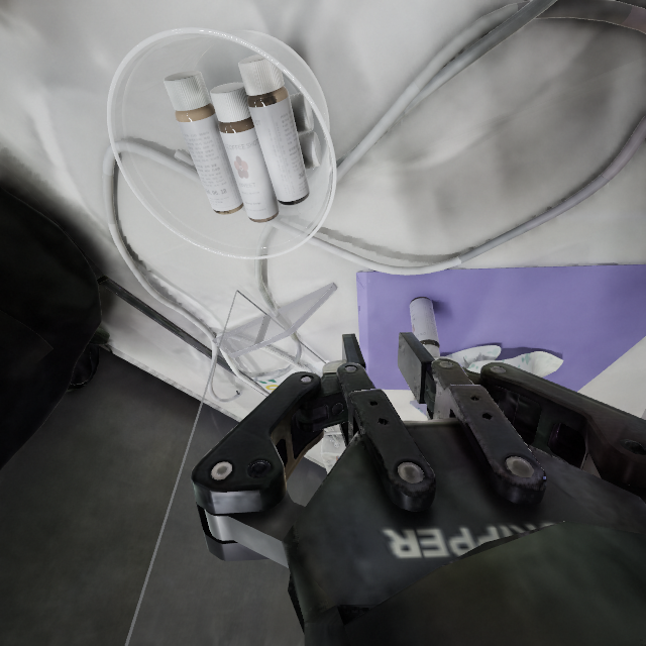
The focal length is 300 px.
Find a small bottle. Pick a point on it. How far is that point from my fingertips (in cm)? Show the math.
Where the fingertips would meet: pixel (376, 348), depth ≈ 17.1 cm
Small bottle: pixel (267, 101), depth ≈ 16.2 cm
Forward = object depth - fingertip depth = 16.2 - 17.1 = -0.9 cm
Right of the fingertips ≈ -5.9 cm
Down from the fingertips ≈ -13.3 cm
Straight-line distance = sqrt(forward^2 + right^2 + down^2) = sqrt((-0.9)^2 + (-5.9)^2 + (-13.3)^2) = 14.6 cm
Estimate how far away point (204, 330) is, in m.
0.408
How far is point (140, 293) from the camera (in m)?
0.372
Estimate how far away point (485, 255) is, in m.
0.282
